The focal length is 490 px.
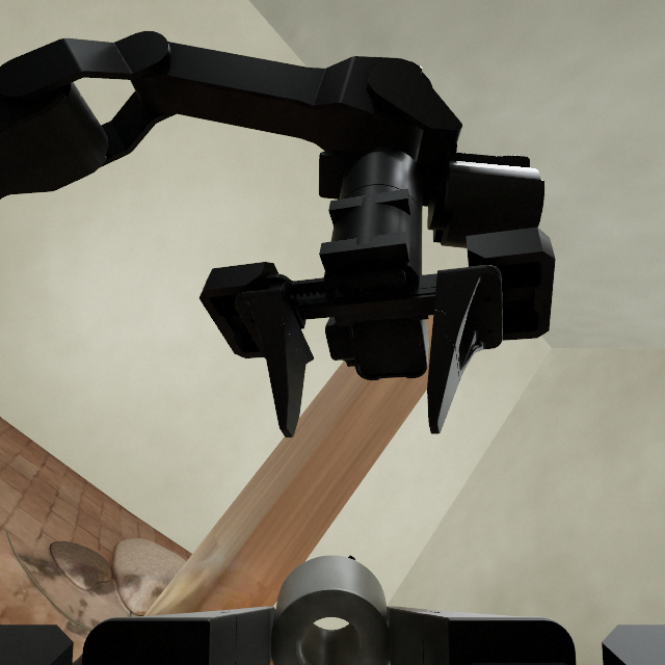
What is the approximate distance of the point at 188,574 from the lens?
62.64 inches

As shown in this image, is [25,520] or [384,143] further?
[25,520]

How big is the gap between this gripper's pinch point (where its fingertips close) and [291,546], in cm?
151.0

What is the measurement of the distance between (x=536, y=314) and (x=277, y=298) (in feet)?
0.453

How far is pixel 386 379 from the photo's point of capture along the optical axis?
5.485ft

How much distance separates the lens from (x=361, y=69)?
0.342m

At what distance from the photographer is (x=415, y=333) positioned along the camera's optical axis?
31.3cm

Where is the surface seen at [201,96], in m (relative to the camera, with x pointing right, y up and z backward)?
(-0.098, 0.176, -0.366)

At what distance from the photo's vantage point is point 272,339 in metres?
0.248

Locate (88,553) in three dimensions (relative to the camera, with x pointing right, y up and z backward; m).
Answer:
(-0.872, -0.791, -1.761)

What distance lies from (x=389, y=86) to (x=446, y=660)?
321 millimetres

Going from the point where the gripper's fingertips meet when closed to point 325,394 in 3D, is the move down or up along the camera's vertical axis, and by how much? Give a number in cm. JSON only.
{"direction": "down", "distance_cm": 12.4}

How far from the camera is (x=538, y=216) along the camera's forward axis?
31.1 cm

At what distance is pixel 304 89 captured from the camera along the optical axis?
13.83 inches

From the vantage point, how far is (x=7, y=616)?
117.1cm

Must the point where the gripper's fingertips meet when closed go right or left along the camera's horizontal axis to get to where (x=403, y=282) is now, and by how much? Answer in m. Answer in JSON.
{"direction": "right", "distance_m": 0.037}

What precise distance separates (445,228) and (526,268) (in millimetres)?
94

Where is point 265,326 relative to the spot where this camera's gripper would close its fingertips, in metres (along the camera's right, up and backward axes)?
(-0.035, 0.107, -0.073)

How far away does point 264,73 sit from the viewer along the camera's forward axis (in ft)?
1.171

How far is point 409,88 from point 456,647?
0.318 meters

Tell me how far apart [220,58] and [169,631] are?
0.370 meters

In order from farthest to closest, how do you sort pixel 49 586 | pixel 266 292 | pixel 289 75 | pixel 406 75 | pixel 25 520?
pixel 25 520, pixel 49 586, pixel 289 75, pixel 406 75, pixel 266 292

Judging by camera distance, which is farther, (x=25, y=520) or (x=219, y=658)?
(x=25, y=520)

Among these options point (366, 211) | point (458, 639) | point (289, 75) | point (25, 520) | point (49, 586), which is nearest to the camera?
point (458, 639)

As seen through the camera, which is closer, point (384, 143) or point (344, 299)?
point (344, 299)

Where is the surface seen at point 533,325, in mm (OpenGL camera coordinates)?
(110, 4, -268)

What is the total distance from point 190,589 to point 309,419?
2.110 feet
